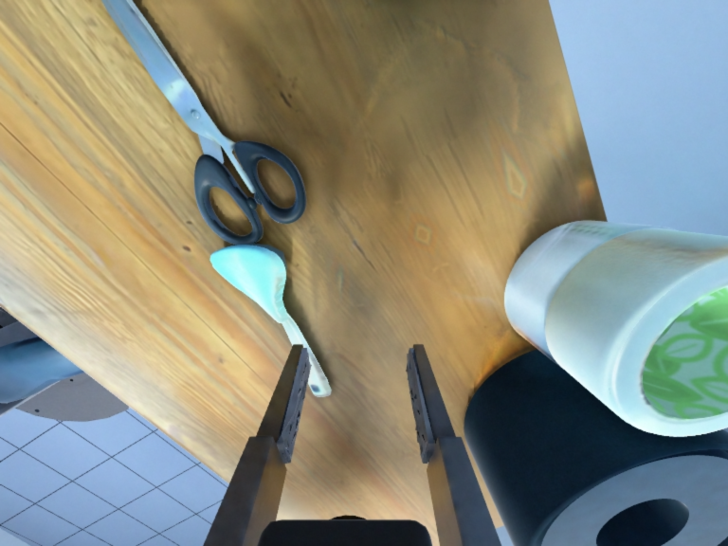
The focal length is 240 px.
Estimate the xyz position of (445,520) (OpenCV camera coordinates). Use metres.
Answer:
(0.022, 0.068, 0.067)

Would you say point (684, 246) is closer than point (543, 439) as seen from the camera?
Yes

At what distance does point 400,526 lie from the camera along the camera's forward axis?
0.033 metres

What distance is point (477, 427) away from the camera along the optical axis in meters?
0.212

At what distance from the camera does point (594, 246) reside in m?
0.142

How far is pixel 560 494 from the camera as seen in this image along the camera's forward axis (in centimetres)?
13.9

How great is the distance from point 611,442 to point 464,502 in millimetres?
147

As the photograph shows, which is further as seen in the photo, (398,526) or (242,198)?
(242,198)

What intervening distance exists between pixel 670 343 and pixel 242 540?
0.820 ft

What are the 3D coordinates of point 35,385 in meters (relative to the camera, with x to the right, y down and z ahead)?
(-0.411, 0.140, 0.303)

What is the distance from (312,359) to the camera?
0.192m

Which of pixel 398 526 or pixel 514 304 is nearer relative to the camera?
pixel 398 526

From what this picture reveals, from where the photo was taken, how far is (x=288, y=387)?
9.2 centimetres

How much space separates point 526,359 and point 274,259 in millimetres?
220

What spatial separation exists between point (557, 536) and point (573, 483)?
4.8 centimetres

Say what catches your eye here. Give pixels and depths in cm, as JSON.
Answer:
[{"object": "utensil", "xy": [256, 281], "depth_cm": 15.8}, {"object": "black handled scissors", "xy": [212, 176], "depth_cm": 14.9}, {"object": "white roll", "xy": [560, 245], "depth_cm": 16.2}]

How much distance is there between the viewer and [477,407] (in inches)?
8.54

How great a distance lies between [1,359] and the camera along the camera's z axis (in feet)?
0.906
